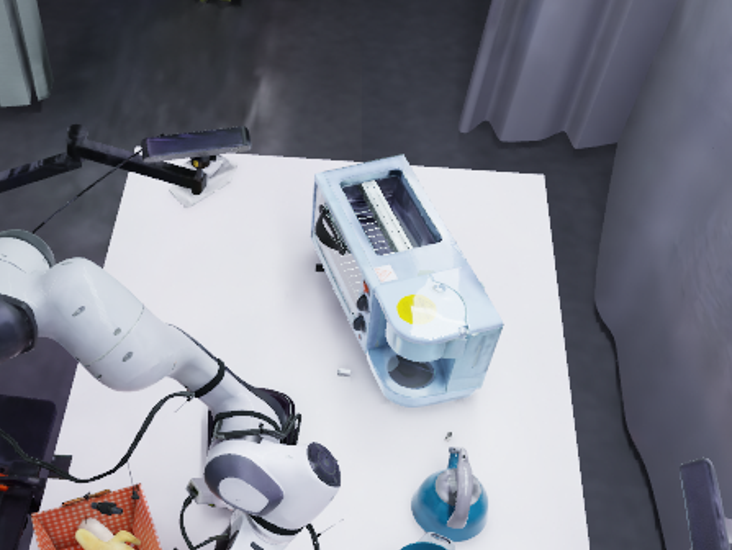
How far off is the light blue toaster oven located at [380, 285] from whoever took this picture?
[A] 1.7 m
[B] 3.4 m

A

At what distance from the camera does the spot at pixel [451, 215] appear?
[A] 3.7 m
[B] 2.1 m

B

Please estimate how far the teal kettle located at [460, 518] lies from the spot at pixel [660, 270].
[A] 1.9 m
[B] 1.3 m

B

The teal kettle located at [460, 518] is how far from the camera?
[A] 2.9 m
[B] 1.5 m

B

